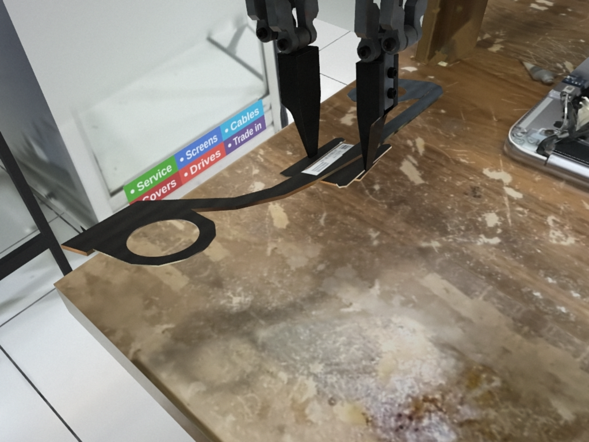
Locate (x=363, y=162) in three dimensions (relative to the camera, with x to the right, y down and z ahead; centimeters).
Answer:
(3.6, -3.0, 31.6)

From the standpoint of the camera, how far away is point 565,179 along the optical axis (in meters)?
0.435

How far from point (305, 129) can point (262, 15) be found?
0.202 feet

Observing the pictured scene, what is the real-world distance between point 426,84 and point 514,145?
3.19 inches

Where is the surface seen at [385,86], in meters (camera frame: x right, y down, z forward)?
(0.043, -0.064, 0.291)

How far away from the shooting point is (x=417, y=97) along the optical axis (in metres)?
0.410

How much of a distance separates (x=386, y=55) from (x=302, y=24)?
53 millimetres

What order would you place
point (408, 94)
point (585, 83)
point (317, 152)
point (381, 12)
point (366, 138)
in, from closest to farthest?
1. point (381, 12)
2. point (366, 138)
3. point (317, 152)
4. point (408, 94)
5. point (585, 83)

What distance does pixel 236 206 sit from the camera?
0.961ft

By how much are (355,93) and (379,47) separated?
14.7cm

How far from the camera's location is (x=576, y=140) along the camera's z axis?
44.9cm

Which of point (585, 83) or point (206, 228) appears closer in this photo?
point (206, 228)

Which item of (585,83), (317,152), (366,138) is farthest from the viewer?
(585,83)

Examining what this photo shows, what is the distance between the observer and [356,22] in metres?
0.268

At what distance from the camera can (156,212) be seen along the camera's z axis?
0.958ft

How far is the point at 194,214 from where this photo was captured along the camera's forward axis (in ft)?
0.945

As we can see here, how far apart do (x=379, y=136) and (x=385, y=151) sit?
0.024m

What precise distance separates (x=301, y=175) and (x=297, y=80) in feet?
0.157

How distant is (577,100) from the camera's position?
48.3 cm

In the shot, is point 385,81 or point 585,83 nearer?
point 385,81

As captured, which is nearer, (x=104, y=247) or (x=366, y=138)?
(x=104, y=247)

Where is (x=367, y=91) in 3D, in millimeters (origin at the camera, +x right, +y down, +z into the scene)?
(34, -61, 290)

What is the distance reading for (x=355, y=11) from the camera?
26.6cm
